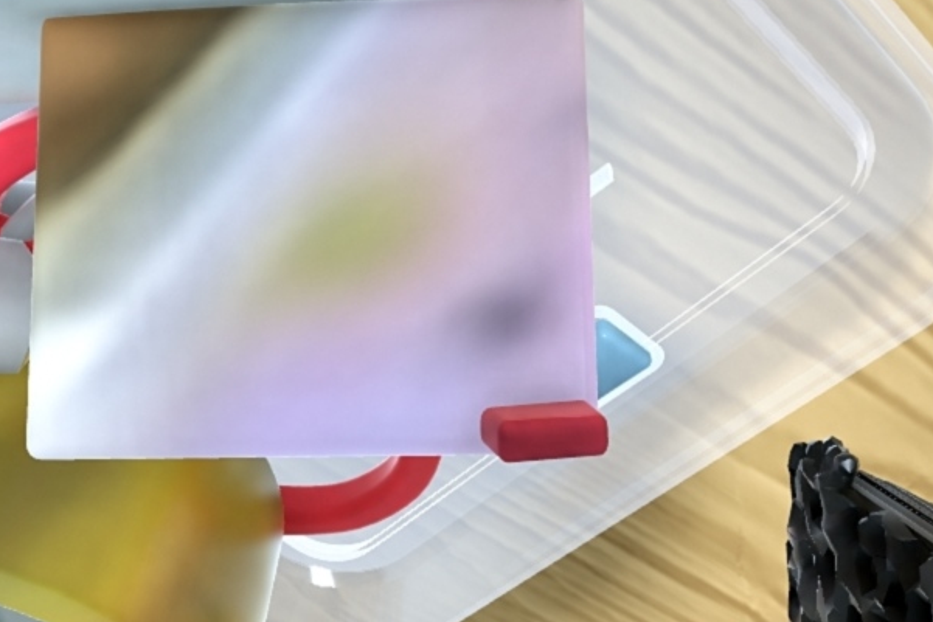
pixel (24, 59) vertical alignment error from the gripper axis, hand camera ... Up: 3.2 centimeters.
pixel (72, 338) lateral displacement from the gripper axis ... Left: 2.6 centimeters.
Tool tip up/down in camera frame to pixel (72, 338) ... Up.
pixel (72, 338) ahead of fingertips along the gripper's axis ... 0.8 centimeters.
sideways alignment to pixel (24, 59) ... Left: 4.1 centimeters.
